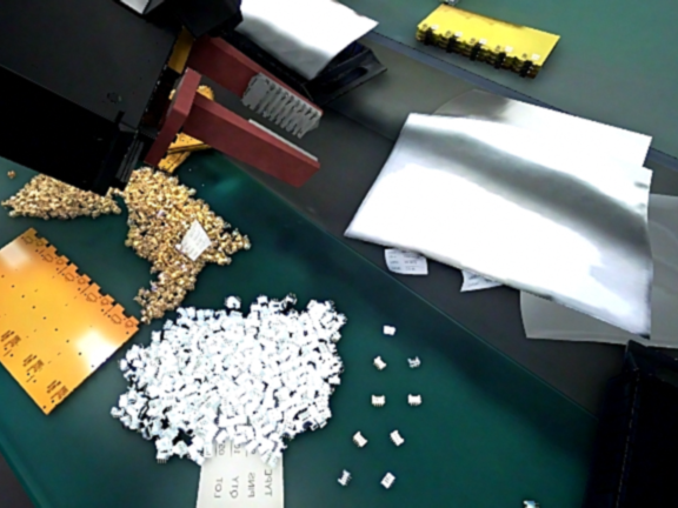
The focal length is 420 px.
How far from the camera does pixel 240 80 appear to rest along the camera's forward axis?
21.7 centimetres

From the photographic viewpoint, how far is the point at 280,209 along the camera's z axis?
50.6cm

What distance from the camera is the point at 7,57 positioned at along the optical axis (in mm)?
116

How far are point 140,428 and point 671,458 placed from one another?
44.9 centimetres

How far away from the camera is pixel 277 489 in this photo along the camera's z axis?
1.108 ft

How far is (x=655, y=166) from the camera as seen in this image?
57.1 centimetres

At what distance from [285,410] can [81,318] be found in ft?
0.75

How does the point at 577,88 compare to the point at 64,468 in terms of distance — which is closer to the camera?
the point at 64,468

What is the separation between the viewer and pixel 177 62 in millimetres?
167

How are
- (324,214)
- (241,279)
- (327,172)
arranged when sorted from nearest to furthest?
1. (241,279)
2. (324,214)
3. (327,172)

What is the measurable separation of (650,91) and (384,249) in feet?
1.66

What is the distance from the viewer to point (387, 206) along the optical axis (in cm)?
51.7

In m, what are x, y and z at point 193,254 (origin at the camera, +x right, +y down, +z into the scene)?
(-0.161, 0.001, 0.449)

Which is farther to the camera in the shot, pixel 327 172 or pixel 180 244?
pixel 327 172

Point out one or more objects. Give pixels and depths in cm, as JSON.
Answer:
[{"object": "large white bag", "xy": [450, 182], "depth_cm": 54.4}, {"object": "yellow circuit board", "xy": [32, 329], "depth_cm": 39.7}]

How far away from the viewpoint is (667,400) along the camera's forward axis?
386mm

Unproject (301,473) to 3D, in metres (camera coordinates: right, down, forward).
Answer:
(-0.032, 0.183, 0.348)

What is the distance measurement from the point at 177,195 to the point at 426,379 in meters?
0.35
